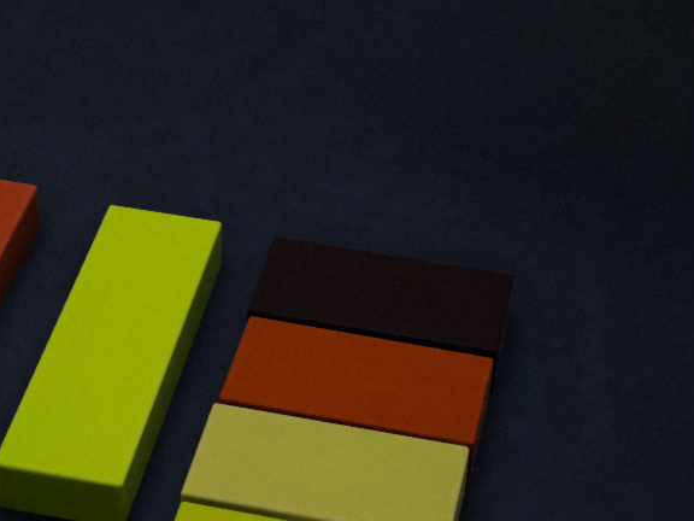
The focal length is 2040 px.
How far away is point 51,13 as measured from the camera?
0.587 m

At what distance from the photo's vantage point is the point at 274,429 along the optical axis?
0.444 metres

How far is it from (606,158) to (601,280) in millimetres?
50

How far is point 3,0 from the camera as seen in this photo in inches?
23.28

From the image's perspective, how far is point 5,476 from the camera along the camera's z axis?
17.14 inches

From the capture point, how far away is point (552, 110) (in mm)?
561

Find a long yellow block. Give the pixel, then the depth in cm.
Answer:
(150,285), 47.8 cm

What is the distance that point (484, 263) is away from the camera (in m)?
0.511

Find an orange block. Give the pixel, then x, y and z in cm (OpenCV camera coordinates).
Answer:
(286, 375), at (-1.4, 2.6, 45.7)

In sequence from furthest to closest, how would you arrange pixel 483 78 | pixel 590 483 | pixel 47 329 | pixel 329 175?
pixel 483 78, pixel 329 175, pixel 47 329, pixel 590 483

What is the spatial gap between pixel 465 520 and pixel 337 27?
0.191 meters

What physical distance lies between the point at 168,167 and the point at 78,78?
1.84 inches

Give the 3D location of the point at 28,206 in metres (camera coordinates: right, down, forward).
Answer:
(-0.078, -0.013, 0.500)

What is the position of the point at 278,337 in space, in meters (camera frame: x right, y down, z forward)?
(-0.016, 0.017, 0.467)

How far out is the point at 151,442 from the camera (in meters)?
0.453

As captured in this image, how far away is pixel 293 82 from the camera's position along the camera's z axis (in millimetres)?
566

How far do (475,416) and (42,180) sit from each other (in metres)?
0.144

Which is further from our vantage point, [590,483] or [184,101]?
[184,101]
